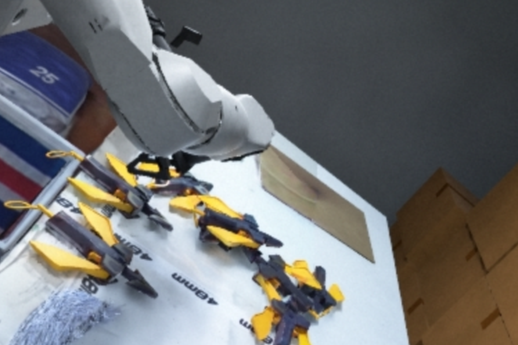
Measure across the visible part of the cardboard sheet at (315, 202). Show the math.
Real size ≈ 44.0 cm
Edges: (260, 162), (371, 243)
Apparent size = √((371 - 260)² + (243 - 162)²) = 137 px
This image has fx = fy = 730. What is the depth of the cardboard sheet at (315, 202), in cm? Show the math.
Depth = focal length × real size / apparent size = 730 × 44.0 / 137 = 234.5 cm
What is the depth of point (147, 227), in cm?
145.4
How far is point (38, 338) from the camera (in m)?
1.003
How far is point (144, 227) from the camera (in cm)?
144.6
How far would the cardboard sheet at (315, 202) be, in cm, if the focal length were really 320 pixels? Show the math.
Depth = focal length × real size / apparent size = 320 × 44.0 / 137 = 102.8 cm
